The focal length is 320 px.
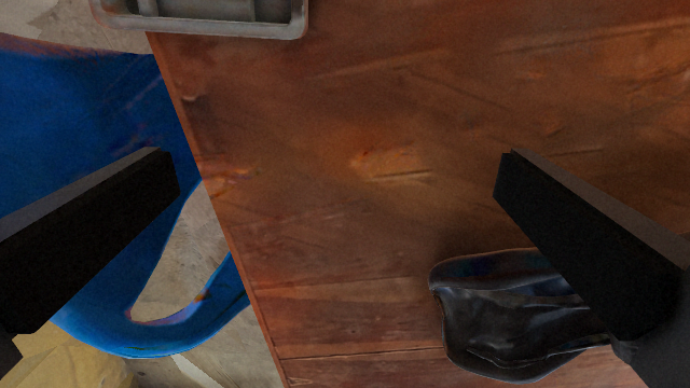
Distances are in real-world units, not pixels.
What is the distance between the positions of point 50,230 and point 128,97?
38.3 centimetres

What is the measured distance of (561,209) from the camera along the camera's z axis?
0.056 m

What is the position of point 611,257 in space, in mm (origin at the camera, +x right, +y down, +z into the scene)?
(38, 9, 45)

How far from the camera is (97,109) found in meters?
0.325

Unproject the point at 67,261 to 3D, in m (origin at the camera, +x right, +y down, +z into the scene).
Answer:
(-0.044, 0.011, 0.051)

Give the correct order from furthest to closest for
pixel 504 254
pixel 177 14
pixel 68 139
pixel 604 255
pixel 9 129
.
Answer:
1. pixel 68 139
2. pixel 9 129
3. pixel 504 254
4. pixel 177 14
5. pixel 604 255

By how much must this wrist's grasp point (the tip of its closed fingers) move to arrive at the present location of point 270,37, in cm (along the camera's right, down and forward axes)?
(-3.9, -8.2, 9.5)

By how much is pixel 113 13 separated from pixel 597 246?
0.780 feet

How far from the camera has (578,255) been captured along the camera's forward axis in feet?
0.170

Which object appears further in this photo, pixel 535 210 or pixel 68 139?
pixel 68 139

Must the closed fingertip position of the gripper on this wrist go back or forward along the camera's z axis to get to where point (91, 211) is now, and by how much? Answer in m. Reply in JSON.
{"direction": "back", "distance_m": 0.027}

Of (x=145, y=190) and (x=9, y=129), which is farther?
(x=9, y=129)

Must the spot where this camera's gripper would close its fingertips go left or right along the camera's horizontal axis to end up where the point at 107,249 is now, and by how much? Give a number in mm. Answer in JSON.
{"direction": "left", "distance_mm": 41}

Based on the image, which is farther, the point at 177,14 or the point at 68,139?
the point at 68,139

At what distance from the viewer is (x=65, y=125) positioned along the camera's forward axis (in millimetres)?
292

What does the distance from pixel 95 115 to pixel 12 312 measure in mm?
361

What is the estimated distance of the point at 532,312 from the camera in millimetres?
256

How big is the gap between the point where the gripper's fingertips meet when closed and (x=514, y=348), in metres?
0.280

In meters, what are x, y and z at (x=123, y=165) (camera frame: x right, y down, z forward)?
(-0.048, -0.006, 0.069)

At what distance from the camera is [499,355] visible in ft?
0.931

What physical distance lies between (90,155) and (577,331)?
46.9cm

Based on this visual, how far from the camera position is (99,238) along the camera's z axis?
2.25 inches

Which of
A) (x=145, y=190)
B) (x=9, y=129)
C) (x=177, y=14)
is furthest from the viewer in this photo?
(x=9, y=129)

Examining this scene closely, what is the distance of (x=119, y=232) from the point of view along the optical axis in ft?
0.203

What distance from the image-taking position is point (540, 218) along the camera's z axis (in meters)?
0.062

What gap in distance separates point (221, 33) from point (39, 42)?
7.93 inches
